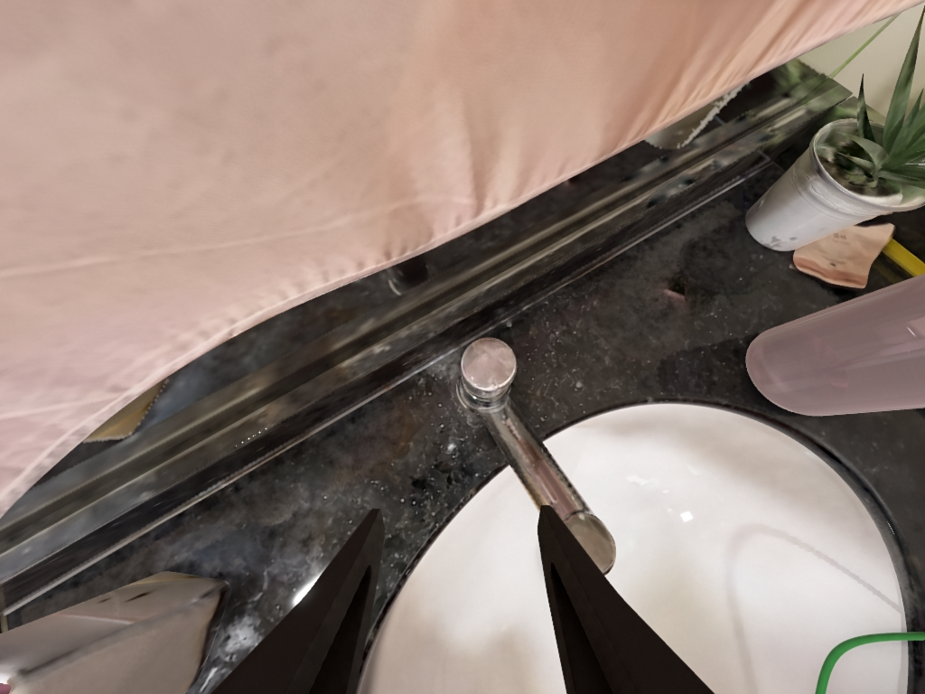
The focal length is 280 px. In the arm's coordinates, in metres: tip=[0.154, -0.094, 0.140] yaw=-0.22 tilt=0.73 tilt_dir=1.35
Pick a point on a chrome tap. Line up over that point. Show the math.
Chrome tap: pixel (498, 359)
Where the gripper would land: (461, 472)
Gap right in the picture: about 0.021 m
Gap up in the picture: about 0.067 m
Picture right, in the arm's axes = (cos(yaw), sin(yaw)) = (cos(-0.22), sin(-0.22)) = (0.976, -0.218)
Picture up, in the arm's axes = (-sin(yaw), cos(yaw)) = (0.218, 0.976)
Move = gap right * picture right + gap up * picture up = 0.021 * (0.976, -0.218) + 0.067 * (0.218, 0.976) = (0.035, 0.061) m
New position = tip + move = (0.154, -0.094) + (0.035, 0.061) = (0.189, -0.033) m
Length of the move = sqrt(0.035^2 + 0.061^2) = 0.070 m
Lined up already (within 0.02 m)? 0.070 >= 0.02, so no
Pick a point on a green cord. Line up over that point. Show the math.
Green cord: pixel (843, 647)
Where the gripper would land: (461, 472)
Gap right in the picture: about 0.243 m
Gap up in the picture: about -0.103 m
Picture right, in the arm's axes = (cos(yaw), sin(yaw)) = (cos(-0.22), sin(-0.22)) = (0.976, -0.218)
Picture up, in the arm's axes = (-sin(yaw), cos(yaw)) = (0.218, 0.976)
Move = gap right * picture right + gap up * picture up = 0.243 * (0.976, -0.218) + (-0.103) * (0.218, 0.976) = (0.215, -0.154) m
New position = tip + move = (0.154, -0.094) + (0.215, -0.154) = (0.369, -0.248) m
Length of the move = sqrt(0.215^2 + (-0.154)^2) = 0.264 m
Lined up already (within 0.02 m)? 0.264 >= 0.02, so no
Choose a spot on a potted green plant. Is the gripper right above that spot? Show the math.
Potted green plant: pixel (837, 186)
Where the gripper would land: (461, 472)
Gap right in the picture: about 0.271 m
Gap up in the picture: about 0.198 m
Picture right, in the arm's axes = (cos(yaw), sin(yaw)) = (cos(-0.22), sin(-0.22)) = (0.976, -0.218)
Picture up, in the arm's axes = (-sin(yaw), cos(yaw)) = (0.218, 0.976)
Move = gap right * picture right + gap up * picture up = 0.271 * (0.976, -0.218) + 0.198 * (0.218, 0.976) = (0.308, 0.134) m
New position = tip + move = (0.154, -0.094) + (0.308, 0.134) = (0.462, 0.040) m
Length of the move = sqrt(0.308^2 + 0.134^2) = 0.336 m
Lined up (within 0.02 m)? 0.336 >= 0.02, so no
